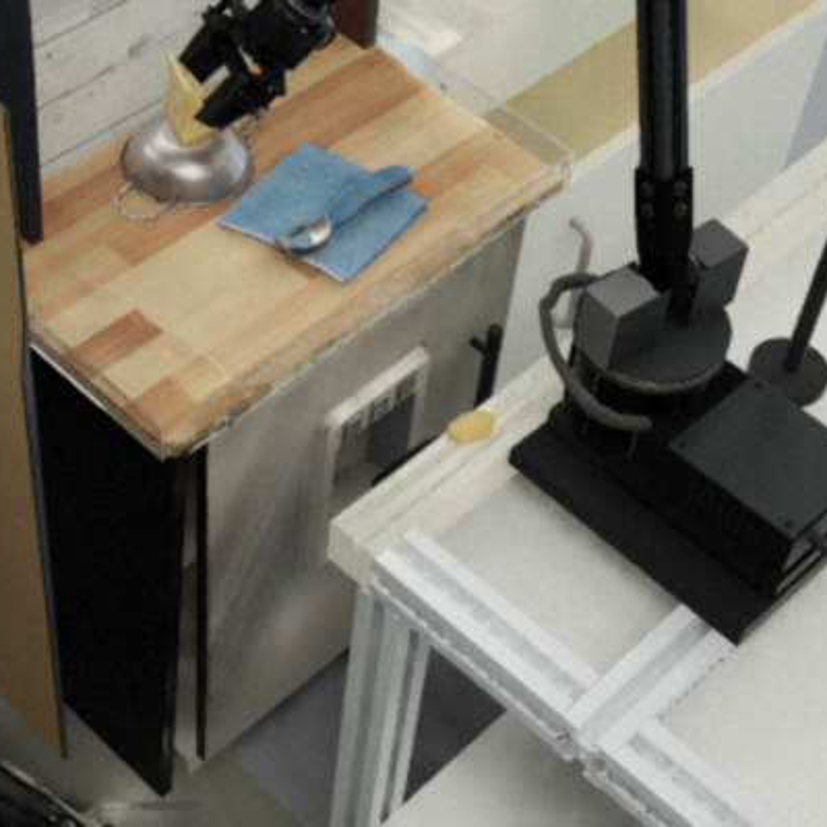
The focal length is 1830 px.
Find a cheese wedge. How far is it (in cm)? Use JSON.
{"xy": [180, 89], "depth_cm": 123.2}
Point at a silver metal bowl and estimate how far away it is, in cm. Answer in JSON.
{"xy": [164, 174], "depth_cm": 128.4}
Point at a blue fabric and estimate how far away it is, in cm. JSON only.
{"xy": [319, 182], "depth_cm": 131.0}
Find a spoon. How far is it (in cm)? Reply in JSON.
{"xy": [321, 232], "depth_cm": 127.3}
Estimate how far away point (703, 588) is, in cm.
111.3
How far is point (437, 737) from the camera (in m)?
1.622
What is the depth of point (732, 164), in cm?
169.3
